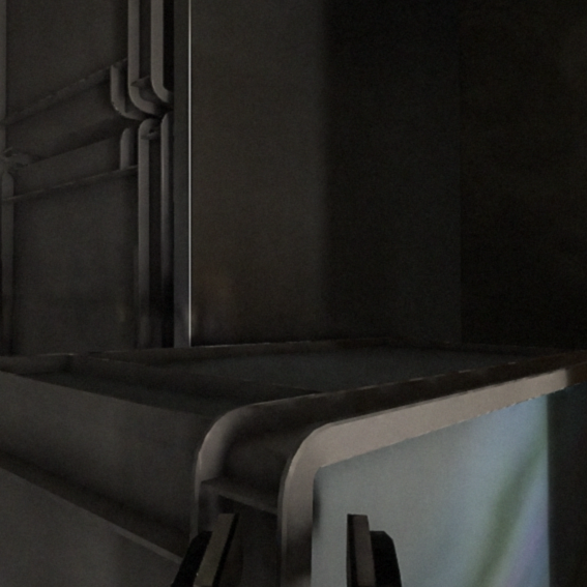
### Note to self: check how much farther point (466, 469) is from the camera than point (209, 477). In cm, please. Round it.
9

### Could you work out the distance between point (216, 355) and point (20, 112)? In cm, please. Round it.
49

### Which of these is closer to the viewer: point (90, 309) or point (216, 355)?
point (216, 355)

### Check whether the distance from the camera to point (20, 112) exceeds 200 cm.
no

### camera to point (548, 401) distance pls
In cm, please. Round it.
38

